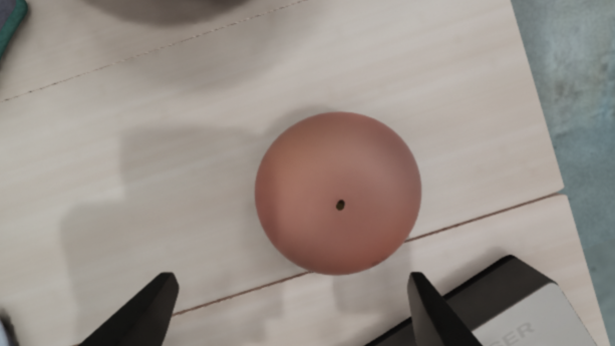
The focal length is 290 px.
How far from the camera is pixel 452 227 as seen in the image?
0.17 metres

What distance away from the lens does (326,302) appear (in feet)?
0.58

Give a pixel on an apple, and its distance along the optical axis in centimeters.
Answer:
[350,189], 10.3 centimeters

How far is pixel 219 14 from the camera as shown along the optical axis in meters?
0.16

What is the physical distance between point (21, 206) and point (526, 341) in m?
0.28

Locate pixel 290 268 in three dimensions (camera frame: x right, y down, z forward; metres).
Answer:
(-0.009, 0.055, 0.175)

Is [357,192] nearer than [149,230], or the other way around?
[357,192]

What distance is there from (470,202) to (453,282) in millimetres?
49

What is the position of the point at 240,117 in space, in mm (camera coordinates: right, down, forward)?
(-38, -32, 166)

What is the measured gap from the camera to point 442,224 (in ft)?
0.55

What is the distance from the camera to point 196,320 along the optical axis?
18.3cm

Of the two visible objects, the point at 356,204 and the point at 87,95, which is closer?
the point at 356,204

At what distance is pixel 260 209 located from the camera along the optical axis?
115mm

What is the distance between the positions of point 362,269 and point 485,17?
150 millimetres

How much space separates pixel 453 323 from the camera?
8.5 centimetres

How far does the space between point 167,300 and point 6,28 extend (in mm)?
175

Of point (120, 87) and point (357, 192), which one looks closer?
point (357, 192)

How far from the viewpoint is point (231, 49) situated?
162 mm
